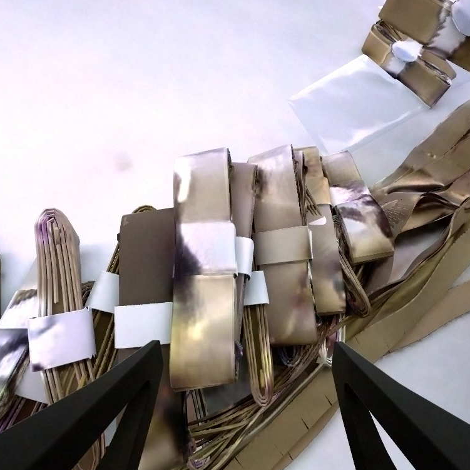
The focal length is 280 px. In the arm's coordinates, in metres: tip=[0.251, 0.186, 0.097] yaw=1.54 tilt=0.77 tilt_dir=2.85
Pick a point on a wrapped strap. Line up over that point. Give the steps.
Wrapped strap: pixel (201, 325)
Going straight down, the gripper lands at: (219, 350)
Gap right in the image ~ -0.013 m
Gap up in the image ~ 0.017 m
Image right, in the arm's axes = (cos(yaw), sin(yaw)) = (cos(1.54), sin(1.54)) = (0.031, 1.000)
Image up, in the arm's axes = (-sin(yaw), cos(yaw)) = (-1.000, 0.031)
Move = gap right * image right + gap up * image up = -0.013 * (0.031, 1.000) + 0.017 * (-1.000, 0.031) = (-0.017, -0.012) m
New position = tip + move = (0.251, 0.186) + (-0.017, -0.012) = (0.234, 0.174) m
Distance to move = sqrt((-0.017)**2 + (-0.012)**2) = 0.021 m
Lined up already (within 0.02 m)? 0.021 >= 0.02, so no
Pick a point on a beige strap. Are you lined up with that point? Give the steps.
Beige strap: pixel (271, 440)
Going straight down, the gripper lands at: (219, 350)
Gap right in the image ~ 0.069 m
Gap up in the image ~ -0.082 m
Image right, in the arm's axes = (cos(yaw), sin(yaw)) = (cos(1.54), sin(1.54)) = (0.031, 1.000)
Image up, in the arm's axes = (-sin(yaw), cos(yaw)) = (-1.000, 0.031)
Move = gap right * image right + gap up * image up = 0.069 * (0.031, 1.000) + (-0.082) * (-1.000, 0.031) = (0.084, 0.066) m
New position = tip + move = (0.251, 0.186) + (0.084, 0.066) = (0.335, 0.252) m
Distance to move = sqrt(0.084**2 + 0.066**2) = 0.107 m
Lined up (within 0.02 m)? 0.107 >= 0.02, so no
